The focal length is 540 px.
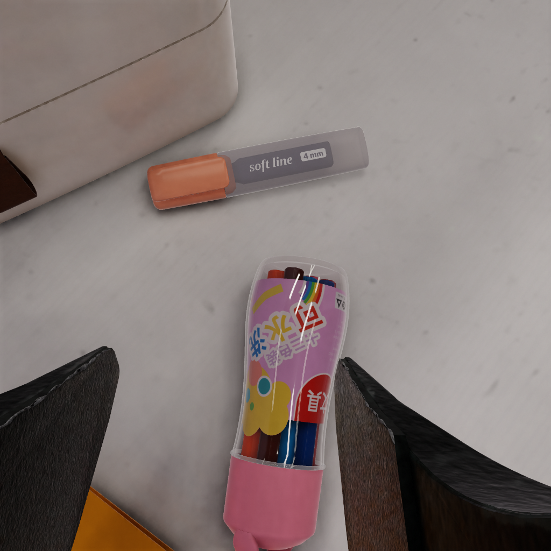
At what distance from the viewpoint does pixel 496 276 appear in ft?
0.971

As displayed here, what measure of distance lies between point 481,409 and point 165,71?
230mm

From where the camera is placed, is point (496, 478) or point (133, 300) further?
point (133, 300)

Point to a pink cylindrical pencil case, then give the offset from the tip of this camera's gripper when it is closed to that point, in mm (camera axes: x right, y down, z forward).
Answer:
[289,436], offset (19, 52, 91)

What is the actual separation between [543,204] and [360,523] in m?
0.253

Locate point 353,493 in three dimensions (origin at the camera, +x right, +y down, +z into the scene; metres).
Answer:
(0.017, 0.049, 0.121)

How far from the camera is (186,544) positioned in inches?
10.31

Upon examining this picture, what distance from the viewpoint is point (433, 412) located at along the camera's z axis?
278mm

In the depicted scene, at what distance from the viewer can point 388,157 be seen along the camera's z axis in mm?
312

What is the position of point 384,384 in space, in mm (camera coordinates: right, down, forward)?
(57, 57, 281)

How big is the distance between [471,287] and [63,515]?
9.42 inches

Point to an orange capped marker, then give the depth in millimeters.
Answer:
(329, 146), 294 millimeters

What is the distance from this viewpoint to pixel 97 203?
303 millimetres

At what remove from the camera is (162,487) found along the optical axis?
268 mm

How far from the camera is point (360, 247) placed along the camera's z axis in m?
0.299

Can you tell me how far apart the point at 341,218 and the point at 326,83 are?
0.086 m

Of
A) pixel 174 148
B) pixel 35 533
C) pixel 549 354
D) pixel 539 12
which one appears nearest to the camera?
pixel 35 533

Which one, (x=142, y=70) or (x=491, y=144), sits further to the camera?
(x=491, y=144)

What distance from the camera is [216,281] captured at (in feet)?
0.963
